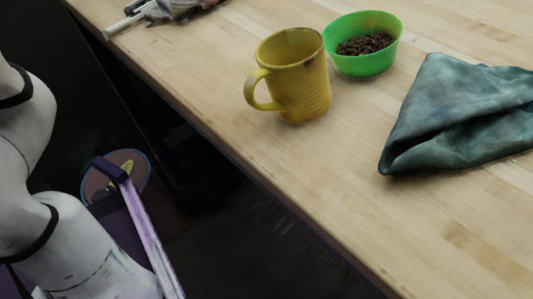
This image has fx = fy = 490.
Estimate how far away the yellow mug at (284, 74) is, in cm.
64.3
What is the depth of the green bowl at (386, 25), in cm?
73.8
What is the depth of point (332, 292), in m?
1.58
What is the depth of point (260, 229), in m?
1.82
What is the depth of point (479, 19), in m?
0.75
